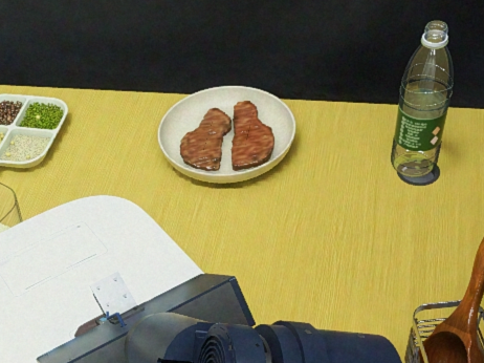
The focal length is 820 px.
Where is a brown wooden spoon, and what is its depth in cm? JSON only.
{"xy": [454, 338], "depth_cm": 91.3}
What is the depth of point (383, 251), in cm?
109.2
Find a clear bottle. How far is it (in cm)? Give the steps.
Location: (414, 113)
Edge pixels: (408, 176), (440, 21)
Apparent span = √((440 − 408)² + (176 − 21)²) = 158 px
Actual span ≈ 22.2 cm
Distance from the camera = focal length × actual span / apparent span = 820 × 22.2 / 158 = 115.2 cm
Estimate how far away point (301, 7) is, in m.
1.327
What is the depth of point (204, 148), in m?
1.248
